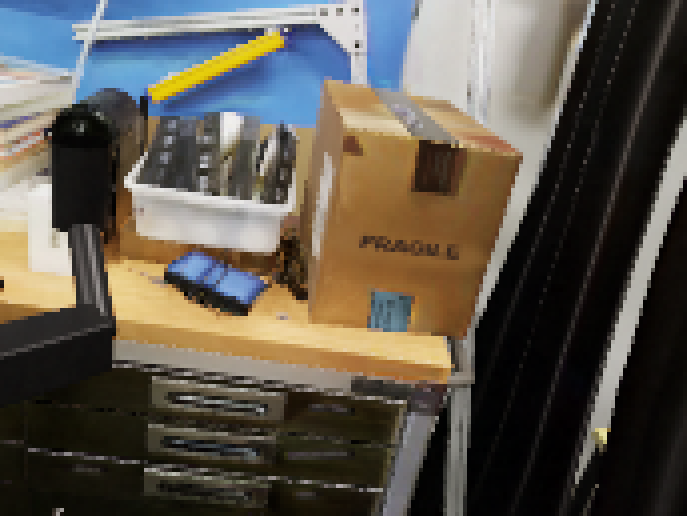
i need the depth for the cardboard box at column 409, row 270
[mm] approximately 899mm
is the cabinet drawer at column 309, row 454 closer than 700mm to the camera no
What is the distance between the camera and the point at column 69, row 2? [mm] approximately 1408mm
